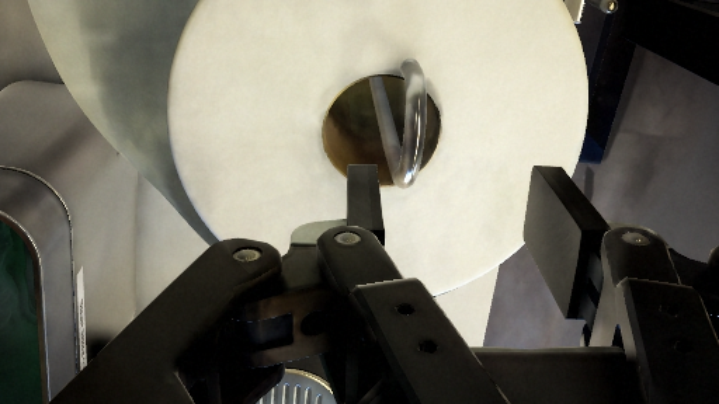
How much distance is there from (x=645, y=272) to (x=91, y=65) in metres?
0.227

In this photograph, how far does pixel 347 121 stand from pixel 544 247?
148mm

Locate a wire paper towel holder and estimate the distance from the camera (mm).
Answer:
(407, 156), 199 mm

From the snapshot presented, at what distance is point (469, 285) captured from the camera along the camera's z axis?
64.2 centimetres

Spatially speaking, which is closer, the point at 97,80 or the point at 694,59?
the point at 97,80

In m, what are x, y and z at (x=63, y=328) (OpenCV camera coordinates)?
(-0.187, 0.080, 0.420)

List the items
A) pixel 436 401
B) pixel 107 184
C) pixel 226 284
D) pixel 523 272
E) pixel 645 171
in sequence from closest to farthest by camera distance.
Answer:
pixel 436 401 < pixel 226 284 < pixel 107 184 < pixel 645 171 < pixel 523 272

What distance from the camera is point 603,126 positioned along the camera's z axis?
1.394 meters

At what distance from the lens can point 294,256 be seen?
129 millimetres

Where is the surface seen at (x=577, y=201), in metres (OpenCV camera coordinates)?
(0.049, 0.000, 0.148)

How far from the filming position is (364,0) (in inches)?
8.15

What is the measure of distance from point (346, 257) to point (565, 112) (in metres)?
0.137

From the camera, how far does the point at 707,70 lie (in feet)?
3.314

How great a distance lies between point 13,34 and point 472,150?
0.438 m

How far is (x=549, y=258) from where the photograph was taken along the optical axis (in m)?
0.154

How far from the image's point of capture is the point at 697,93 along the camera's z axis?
1.481 meters

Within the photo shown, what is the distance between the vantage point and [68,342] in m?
0.432

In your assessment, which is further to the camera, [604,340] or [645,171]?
[645,171]
